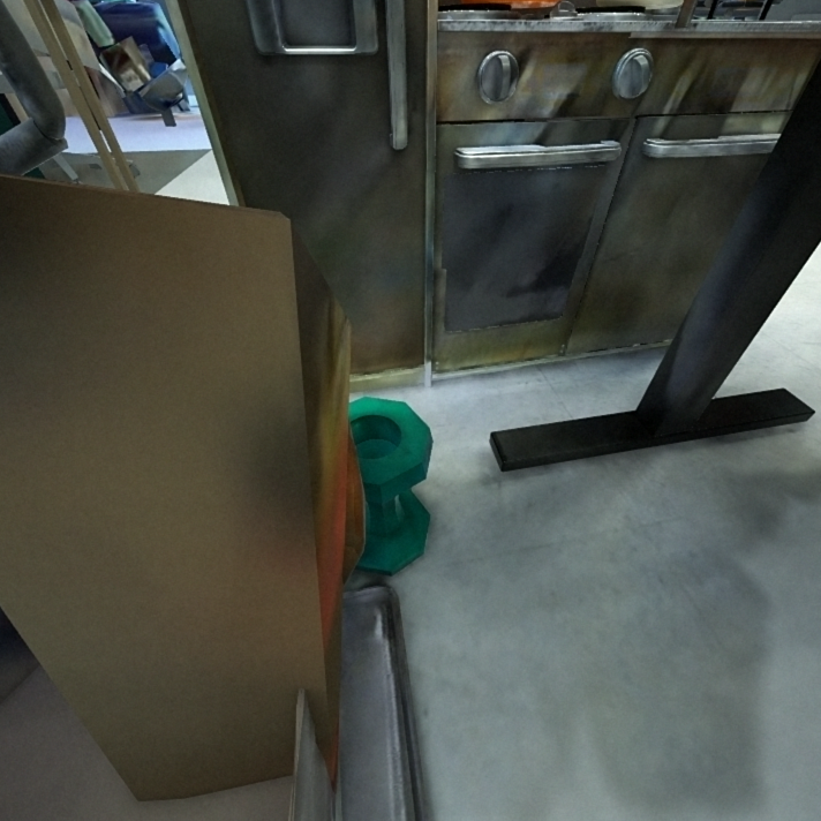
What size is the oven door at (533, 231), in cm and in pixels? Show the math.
Physical size ~ 42.6 cm
Edge pixels: (531, 357), (535, 121)
Size in pixels = sqrt((535 - 531)**2 + (357 - 121)**2) = 236 px
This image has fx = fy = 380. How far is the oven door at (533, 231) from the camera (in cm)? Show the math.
Depth = focal length * physical size / size in pixels = 380 * 42.6 / 236 = 68.6 cm
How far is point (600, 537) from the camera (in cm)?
55.6
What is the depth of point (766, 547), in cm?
54.5
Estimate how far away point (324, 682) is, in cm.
21.3
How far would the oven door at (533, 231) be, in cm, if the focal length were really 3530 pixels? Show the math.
Depth = focal length * physical size / size in pixels = 3530 * 42.6 / 236 = 637.2 cm
